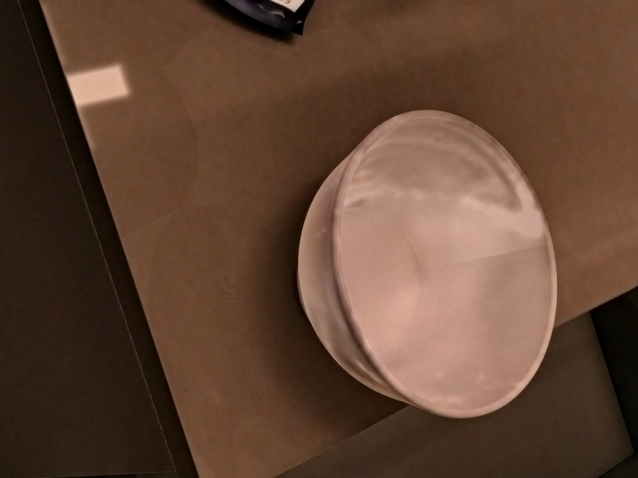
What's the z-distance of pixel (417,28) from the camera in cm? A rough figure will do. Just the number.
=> 63
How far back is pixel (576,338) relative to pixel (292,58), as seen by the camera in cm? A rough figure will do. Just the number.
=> 45
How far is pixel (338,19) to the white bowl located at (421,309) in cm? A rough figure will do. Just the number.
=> 15
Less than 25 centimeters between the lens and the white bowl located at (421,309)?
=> no
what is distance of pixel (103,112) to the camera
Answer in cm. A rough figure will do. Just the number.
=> 50
